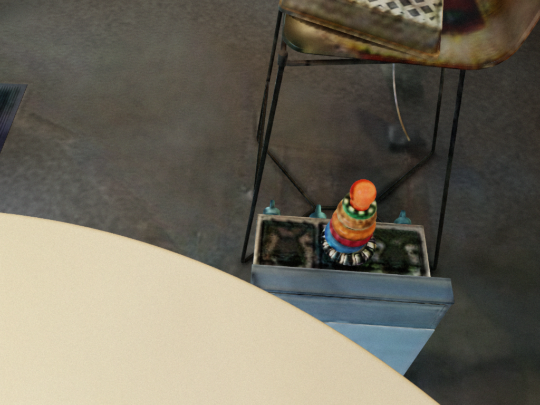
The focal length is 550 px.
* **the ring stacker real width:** 93 millimeters
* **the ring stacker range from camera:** 1093 millimeters
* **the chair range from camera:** 1055 millimeters
